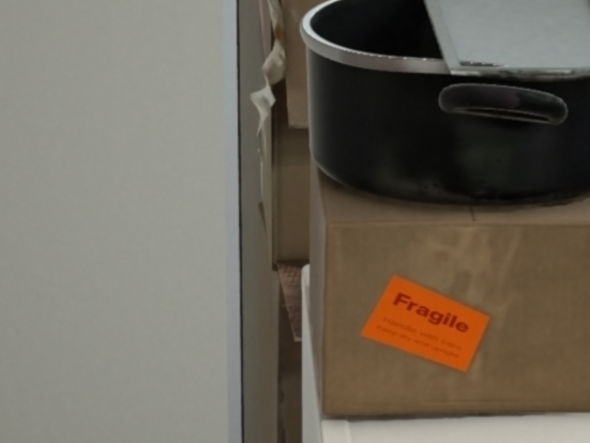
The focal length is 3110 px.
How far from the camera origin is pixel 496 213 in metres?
2.31

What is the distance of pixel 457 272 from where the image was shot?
7.563 feet

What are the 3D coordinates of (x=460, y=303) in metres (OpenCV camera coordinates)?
(0.124, 0.061, 2.313)

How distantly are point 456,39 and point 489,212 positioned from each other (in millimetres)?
139

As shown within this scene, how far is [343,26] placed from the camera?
246.1 centimetres

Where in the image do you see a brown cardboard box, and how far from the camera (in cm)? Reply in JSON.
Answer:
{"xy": [495, 345], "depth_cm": 232.7}

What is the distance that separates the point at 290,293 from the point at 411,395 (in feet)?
3.42

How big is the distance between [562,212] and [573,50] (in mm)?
121

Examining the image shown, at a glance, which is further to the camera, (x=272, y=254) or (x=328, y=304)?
(x=272, y=254)

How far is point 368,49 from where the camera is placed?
248.6 centimetres

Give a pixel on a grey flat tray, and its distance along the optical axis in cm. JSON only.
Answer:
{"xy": [508, 32], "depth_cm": 236.9}

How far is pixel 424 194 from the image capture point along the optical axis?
2.31 meters

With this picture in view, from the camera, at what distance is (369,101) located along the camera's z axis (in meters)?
2.31

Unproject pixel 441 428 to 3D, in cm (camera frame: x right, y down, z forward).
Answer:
(11.0, 15.5, 232.4)

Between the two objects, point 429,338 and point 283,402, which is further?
point 283,402

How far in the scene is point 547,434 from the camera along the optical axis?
2.31m

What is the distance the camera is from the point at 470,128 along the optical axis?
229.4 centimetres

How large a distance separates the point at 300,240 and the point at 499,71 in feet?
3.96
